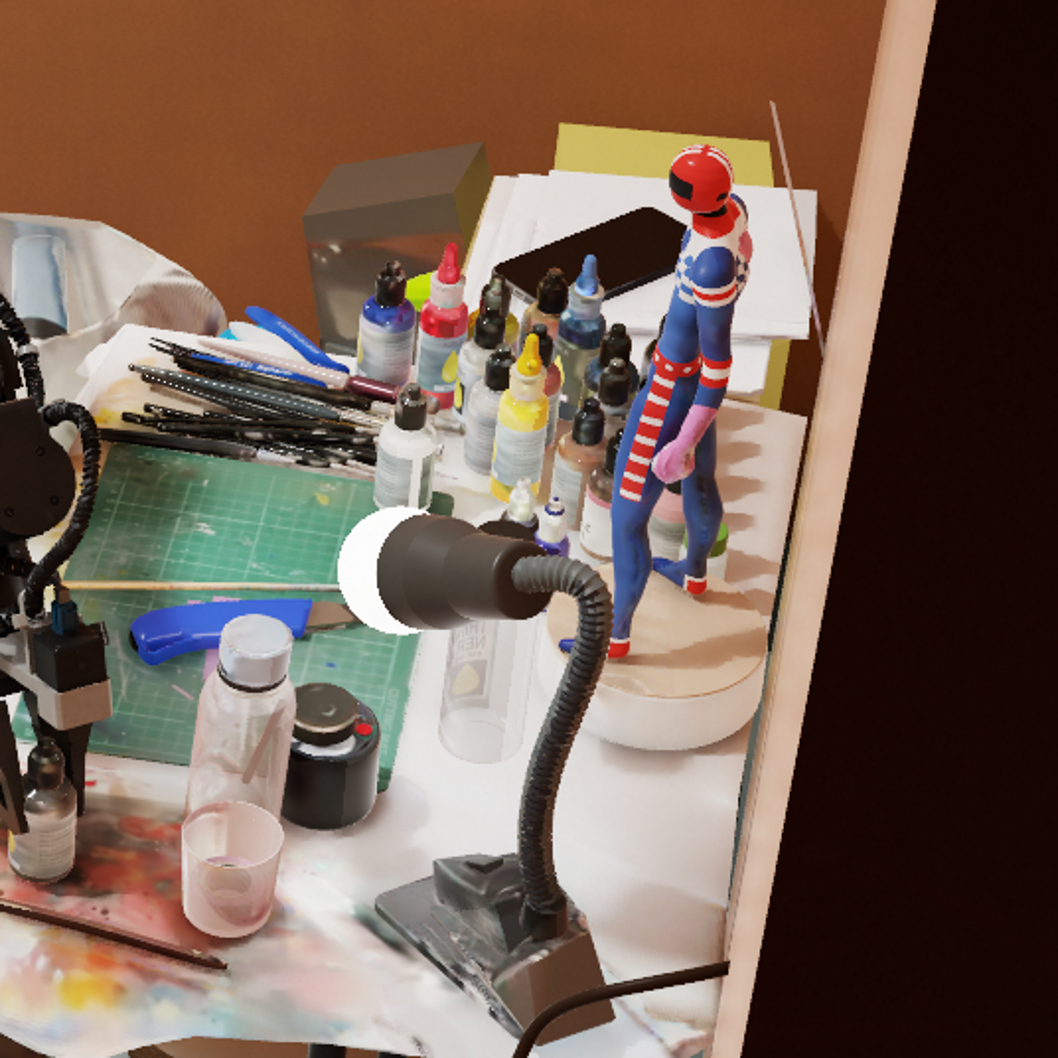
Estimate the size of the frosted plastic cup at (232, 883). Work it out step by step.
Actual size ≈ 7.4 cm
Edge pixels: (232, 801), (232, 937)
Apparent size = 937 − 801 = 136 px
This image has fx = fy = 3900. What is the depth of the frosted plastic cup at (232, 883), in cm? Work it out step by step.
Depth = focal length × actual size / apparent size = 3900 × 7.4 / 136 = 212.2 cm
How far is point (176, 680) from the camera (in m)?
2.28
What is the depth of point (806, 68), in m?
3.18
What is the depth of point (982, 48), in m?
0.81
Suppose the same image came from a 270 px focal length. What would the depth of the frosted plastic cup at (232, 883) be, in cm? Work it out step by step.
Depth = focal length × actual size / apparent size = 270 × 7.4 / 136 = 14.7 cm
